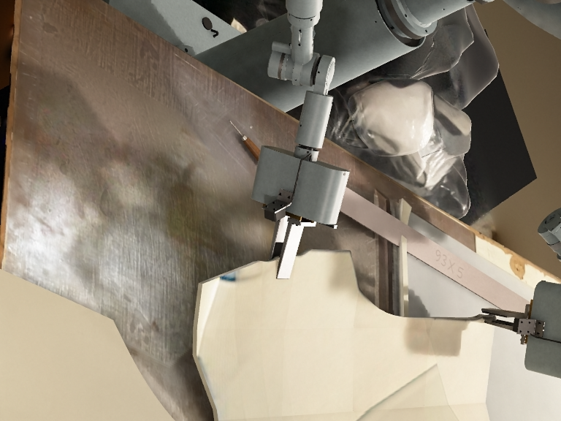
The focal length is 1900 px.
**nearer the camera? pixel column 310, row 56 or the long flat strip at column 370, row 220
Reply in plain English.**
Between pixel column 310, row 56 and the long flat strip at column 370, row 220, the one that comes first in depth is pixel column 310, row 56.

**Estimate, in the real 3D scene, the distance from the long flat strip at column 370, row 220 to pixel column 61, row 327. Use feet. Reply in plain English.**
The 3D distance between the long flat strip at column 370, row 220 and pixel column 61, row 327 comes to 2.7 feet.

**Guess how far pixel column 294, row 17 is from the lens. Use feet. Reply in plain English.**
Pixel column 294, row 17 is at a depth of 9.0 feet.

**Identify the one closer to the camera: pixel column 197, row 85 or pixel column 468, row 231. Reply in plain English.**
Of pixel column 468, row 231 and pixel column 197, row 85, the one nearer the lens is pixel column 197, row 85.

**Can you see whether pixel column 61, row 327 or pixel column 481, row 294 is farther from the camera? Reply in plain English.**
Measured from the camera, the farther of pixel column 61, row 327 and pixel column 481, row 294 is pixel column 481, row 294.

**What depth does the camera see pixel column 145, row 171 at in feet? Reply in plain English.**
Pixel column 145, row 171 lies at roughly 9.5 feet from the camera.

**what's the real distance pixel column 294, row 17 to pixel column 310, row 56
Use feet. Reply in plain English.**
Pixel column 310, row 56 lies at a distance from pixel column 294, row 17 of about 0.3 feet.

